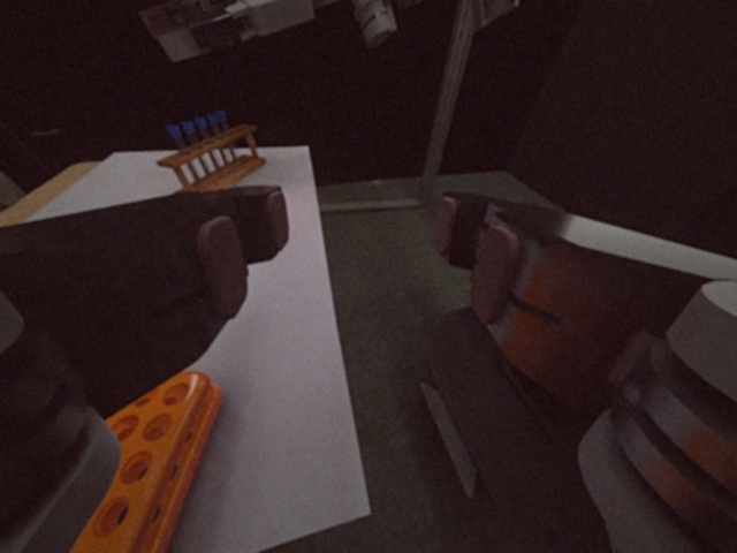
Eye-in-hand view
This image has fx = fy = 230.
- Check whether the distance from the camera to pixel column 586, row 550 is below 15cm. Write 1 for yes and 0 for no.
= 0
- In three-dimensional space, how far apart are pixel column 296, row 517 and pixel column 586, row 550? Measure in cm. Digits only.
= 53.8
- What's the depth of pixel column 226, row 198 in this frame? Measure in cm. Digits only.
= 8.7
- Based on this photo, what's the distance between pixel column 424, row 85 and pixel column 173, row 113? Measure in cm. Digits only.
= 148.9
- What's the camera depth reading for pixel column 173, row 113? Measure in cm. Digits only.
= 124.9
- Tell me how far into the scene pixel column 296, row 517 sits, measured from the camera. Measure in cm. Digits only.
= 16.6
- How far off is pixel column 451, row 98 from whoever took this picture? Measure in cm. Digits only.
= 116.5
